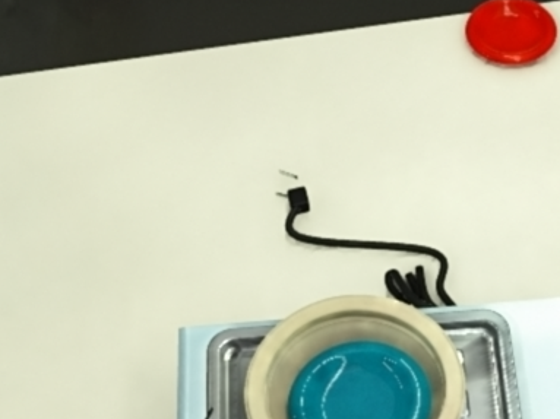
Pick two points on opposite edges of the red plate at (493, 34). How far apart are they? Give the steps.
True size ≈ 9.9 cm
Edge pixels: (465, 30), (556, 30)
Size in the image = 556 − 465 = 91 px
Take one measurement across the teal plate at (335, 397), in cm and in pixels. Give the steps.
True size ≈ 10.4 cm
Edge pixels: (288, 403), (430, 403)
Size in the image = 430 − 288 = 142 px
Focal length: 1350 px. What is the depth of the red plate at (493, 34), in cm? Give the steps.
Depth = focal length × true size / size in the image = 1350 × 9.9 / 91 = 146.9 cm
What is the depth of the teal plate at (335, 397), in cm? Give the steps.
Depth = focal length × true size / size in the image = 1350 × 10.4 / 142 = 98.9 cm
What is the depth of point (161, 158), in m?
1.387
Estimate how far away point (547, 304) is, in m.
1.037
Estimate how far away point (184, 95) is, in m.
1.433
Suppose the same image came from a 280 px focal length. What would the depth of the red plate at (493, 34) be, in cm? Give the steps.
Depth = focal length × true size / size in the image = 280 × 9.9 / 91 = 30.5 cm
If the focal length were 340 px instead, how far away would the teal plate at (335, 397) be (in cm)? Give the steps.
Depth = focal length × true size / size in the image = 340 × 10.4 / 142 = 24.9 cm
